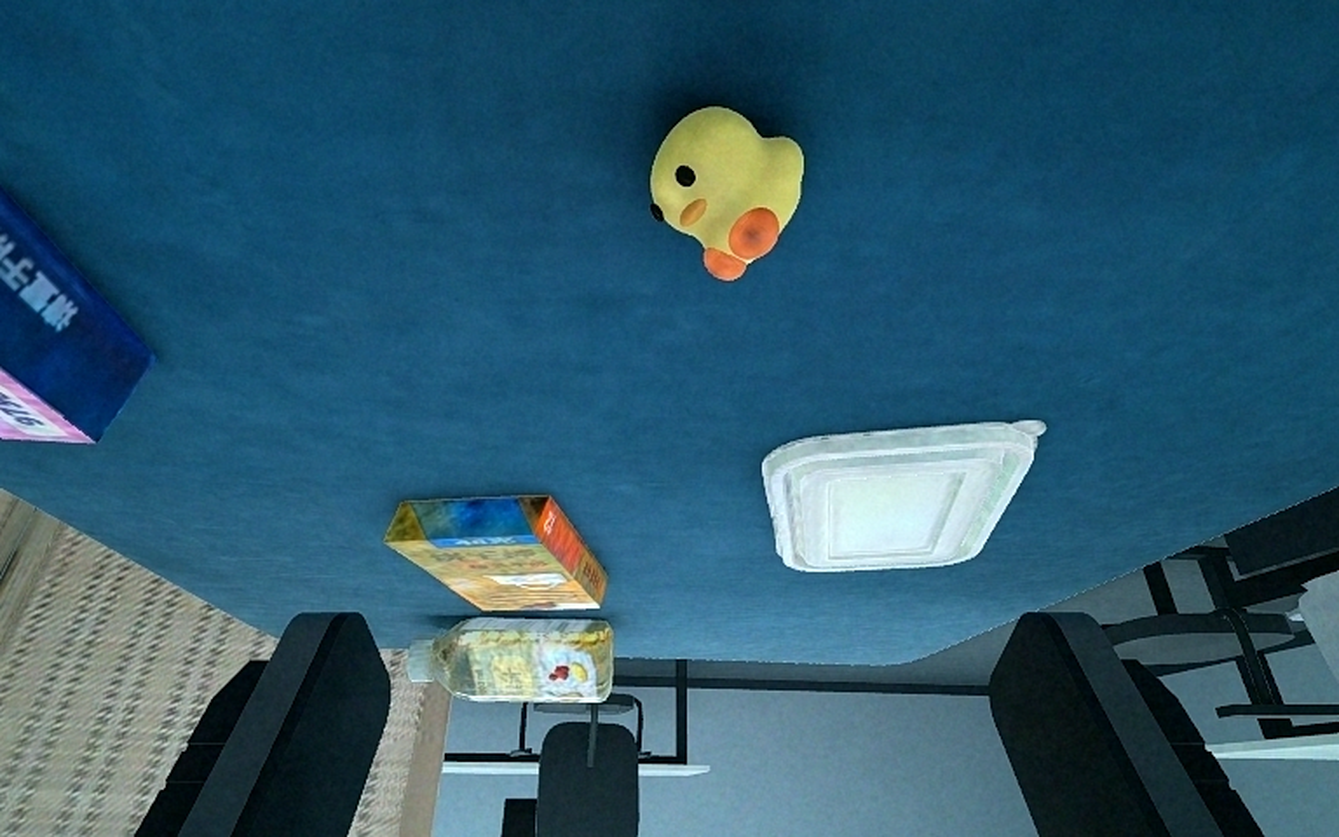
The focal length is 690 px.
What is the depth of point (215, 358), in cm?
25.8
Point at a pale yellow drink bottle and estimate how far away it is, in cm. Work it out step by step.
Position in the image: (536, 673)
Edges: (430, 658), (613, 662)
Size in the image = √((613 - 430)² + (662 - 658)²) = 183 px
Actual size ≈ 15.5 cm
Depth = focal length × actual size / size in the image = 690 × 15.5 / 183 = 58.4 cm
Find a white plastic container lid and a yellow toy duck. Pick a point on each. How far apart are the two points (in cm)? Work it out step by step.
White plastic container lid: at (968, 475), depth ≈ 32.2 cm
Yellow toy duck: at (734, 208), depth ≈ 15.7 cm
Difference across the image ≈ 14.5 cm
Depth difference = 32.2 - 15.7 = 16.5 cm
Total distance = √(difference across the image² + depth difference²) = √(14.5² + 16.5²) = 22.0 cm
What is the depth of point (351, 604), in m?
0.577
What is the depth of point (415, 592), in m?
0.543
